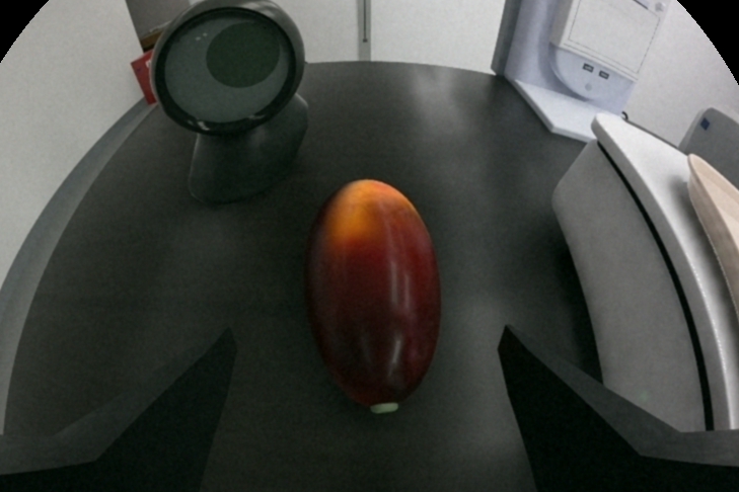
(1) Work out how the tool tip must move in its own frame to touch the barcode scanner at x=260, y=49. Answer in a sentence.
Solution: Move the gripper 2.4 inches to the left, 4.5 inches up and 4.4 inches forward.
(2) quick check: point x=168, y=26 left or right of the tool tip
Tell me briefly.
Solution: Confirmed: left.
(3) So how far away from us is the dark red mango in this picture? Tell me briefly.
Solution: It's 4.4 inches away.
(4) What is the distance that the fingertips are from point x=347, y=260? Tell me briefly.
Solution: Point x=347, y=260 is 1.6 inches away.
